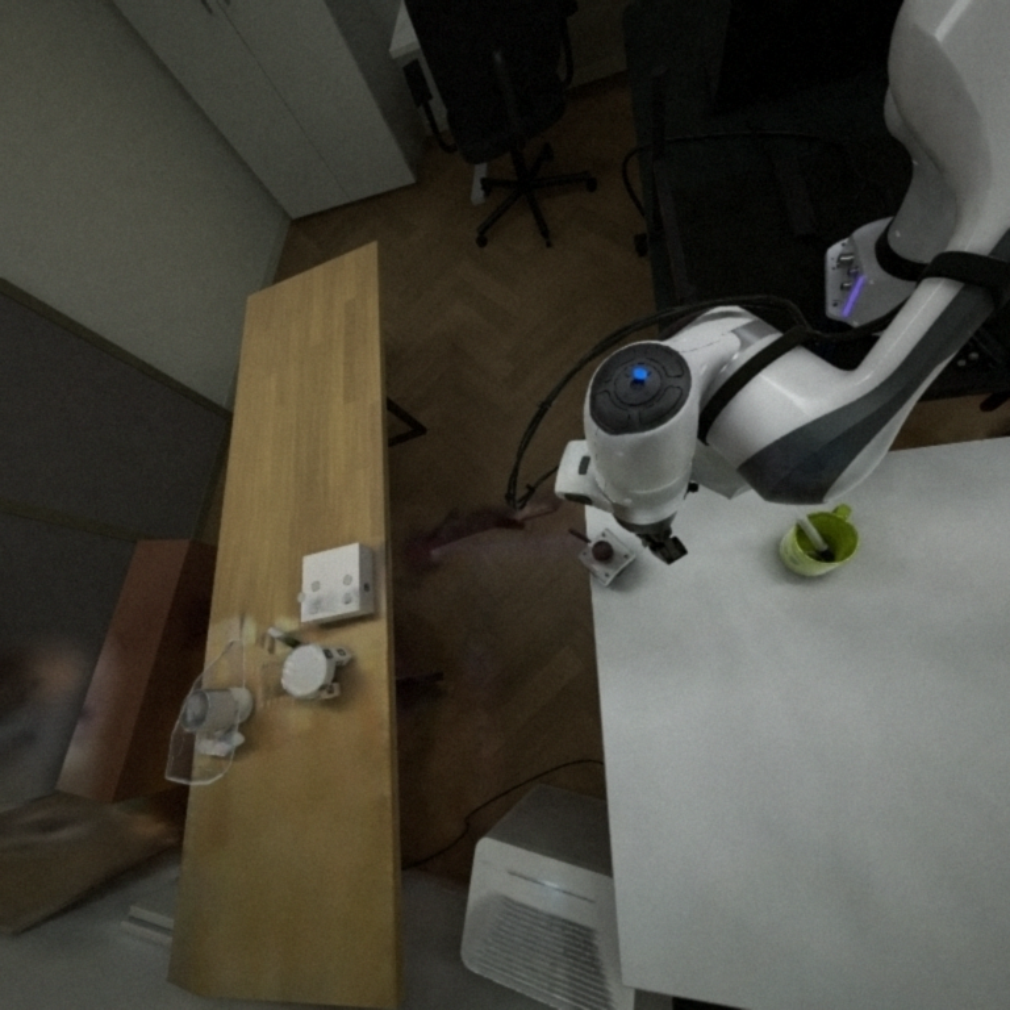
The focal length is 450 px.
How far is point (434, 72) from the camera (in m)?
1.519
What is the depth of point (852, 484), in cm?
31.0
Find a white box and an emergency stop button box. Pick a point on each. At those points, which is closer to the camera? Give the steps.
White box: at (333, 599), depth ≈ 103.2 cm
Emergency stop button box: at (604, 551), depth ≈ 77.8 cm
Comparison: 77.8 < 103.2
Closer to the camera: emergency stop button box
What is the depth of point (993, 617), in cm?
66.9
